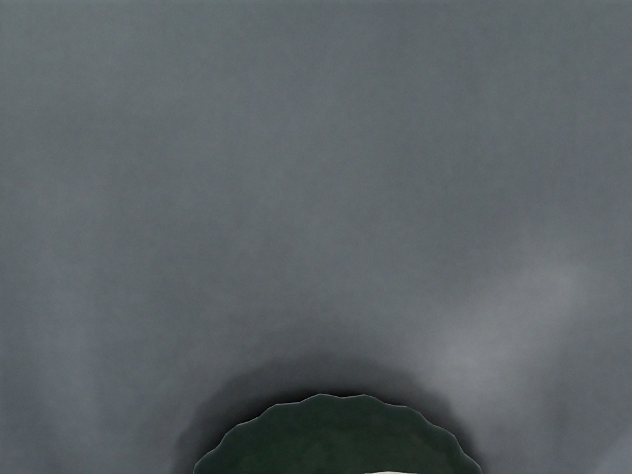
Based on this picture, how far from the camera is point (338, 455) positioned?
0.311ft

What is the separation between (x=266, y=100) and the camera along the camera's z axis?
8.7 centimetres

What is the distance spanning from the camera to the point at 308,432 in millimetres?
94

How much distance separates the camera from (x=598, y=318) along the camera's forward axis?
9.7 cm

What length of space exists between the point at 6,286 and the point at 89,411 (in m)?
0.021

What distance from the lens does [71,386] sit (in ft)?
0.329

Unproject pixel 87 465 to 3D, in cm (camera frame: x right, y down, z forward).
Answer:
(-3.3, 3.3, 10.5)

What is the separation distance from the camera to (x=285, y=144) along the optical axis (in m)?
0.089

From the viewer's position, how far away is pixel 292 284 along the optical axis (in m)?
0.095

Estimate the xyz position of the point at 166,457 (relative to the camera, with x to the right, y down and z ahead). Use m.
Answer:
(-0.021, 0.032, 0.104)

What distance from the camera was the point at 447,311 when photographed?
9.6cm

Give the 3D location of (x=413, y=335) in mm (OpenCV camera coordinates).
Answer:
(13, 13, 98)

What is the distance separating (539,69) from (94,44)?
0.171 feet

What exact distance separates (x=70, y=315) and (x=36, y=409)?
16 mm

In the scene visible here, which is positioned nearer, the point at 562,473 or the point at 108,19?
the point at 108,19

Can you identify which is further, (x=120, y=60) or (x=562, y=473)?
(x=562, y=473)

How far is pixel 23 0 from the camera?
83 mm

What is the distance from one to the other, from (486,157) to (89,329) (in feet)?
0.184

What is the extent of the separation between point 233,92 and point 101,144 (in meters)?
0.018
